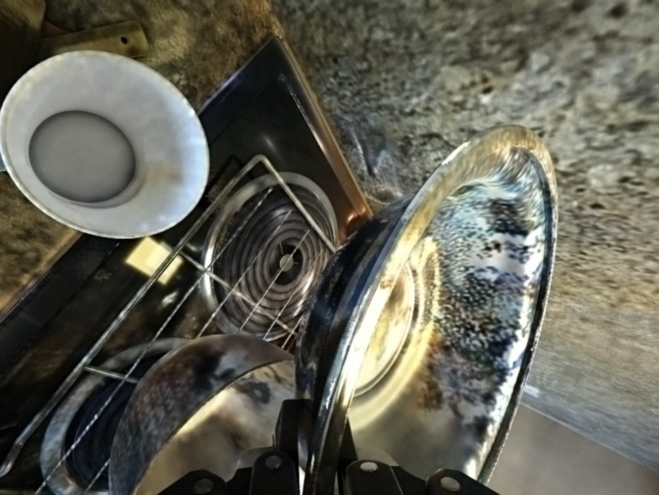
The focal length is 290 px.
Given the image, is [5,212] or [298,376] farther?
[5,212]

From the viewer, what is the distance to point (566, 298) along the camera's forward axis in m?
0.48

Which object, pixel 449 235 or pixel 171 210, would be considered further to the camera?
pixel 449 235

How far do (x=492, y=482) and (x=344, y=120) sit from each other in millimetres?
1186

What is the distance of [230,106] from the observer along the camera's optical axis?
0.971 ft

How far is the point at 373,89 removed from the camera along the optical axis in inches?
13.59

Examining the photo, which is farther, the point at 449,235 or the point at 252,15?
the point at 252,15

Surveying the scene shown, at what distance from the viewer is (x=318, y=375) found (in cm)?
10.9

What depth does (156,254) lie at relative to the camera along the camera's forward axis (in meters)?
0.27

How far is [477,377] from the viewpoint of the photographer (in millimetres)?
252

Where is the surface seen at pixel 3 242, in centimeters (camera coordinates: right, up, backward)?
(-25.2, 0.4, -19.6)

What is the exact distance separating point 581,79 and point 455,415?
273 millimetres

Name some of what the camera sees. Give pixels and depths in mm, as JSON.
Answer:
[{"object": "wire rack", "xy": [36, 421], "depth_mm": 208}, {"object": "white cup", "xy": [76, 125], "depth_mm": 187}, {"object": "shallow shiny steel bowl", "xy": [408, 309], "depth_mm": 250}]

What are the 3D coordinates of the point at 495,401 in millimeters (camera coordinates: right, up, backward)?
(121, -116, -240)

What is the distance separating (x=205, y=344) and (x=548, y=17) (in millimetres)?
358

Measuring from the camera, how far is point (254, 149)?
1.081ft

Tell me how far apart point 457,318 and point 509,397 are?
0.07 m

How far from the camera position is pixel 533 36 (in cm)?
24.1
